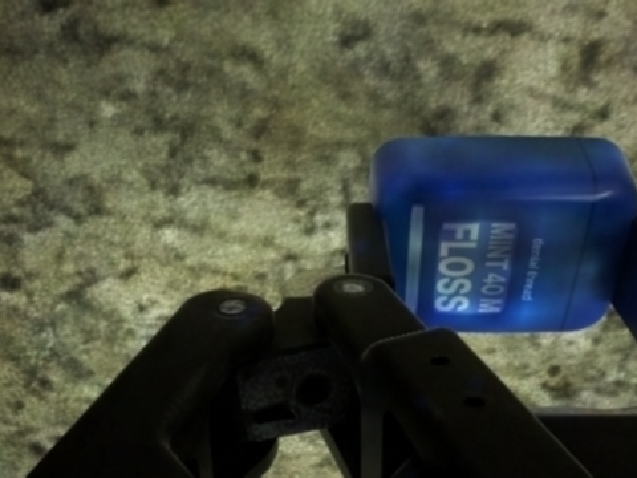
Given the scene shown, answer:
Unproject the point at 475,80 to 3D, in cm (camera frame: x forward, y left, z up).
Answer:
(21.4, -4.1, 4.1)

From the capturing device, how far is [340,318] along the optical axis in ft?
0.387

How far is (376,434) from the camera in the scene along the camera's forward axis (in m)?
0.106

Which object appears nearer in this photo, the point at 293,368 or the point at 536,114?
the point at 293,368

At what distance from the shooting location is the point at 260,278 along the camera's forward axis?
0.842 ft

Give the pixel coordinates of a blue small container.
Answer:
(487,240)

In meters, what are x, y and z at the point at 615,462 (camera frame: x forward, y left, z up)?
(0.091, -0.033, -0.025)

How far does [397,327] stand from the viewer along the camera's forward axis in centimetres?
11.5

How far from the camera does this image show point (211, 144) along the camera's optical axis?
0.226 m

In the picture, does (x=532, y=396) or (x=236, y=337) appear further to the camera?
(x=532, y=396)

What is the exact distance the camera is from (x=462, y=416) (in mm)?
89

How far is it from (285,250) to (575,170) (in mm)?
113

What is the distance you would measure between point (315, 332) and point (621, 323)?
175mm

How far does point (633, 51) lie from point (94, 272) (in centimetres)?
16.7

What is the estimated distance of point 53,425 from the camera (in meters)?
0.301

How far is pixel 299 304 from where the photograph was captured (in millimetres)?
134

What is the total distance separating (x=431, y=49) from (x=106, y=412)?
141mm
